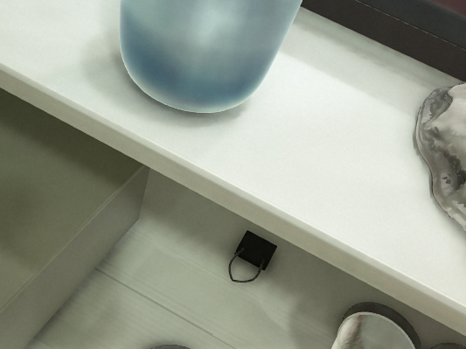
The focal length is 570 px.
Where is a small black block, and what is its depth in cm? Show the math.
Location: (253, 243)
Edges: (234, 252), (265, 269)
Size in pixels = √((265 - 234)² + (269 - 252)²) = 35 px
Real size ≈ 3.8 cm
Depth = focal length × real size / size in pixels = 570 × 3.8 / 35 = 61.9 cm
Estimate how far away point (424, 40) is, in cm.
49.8
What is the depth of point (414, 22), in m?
0.39
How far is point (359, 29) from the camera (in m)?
0.52
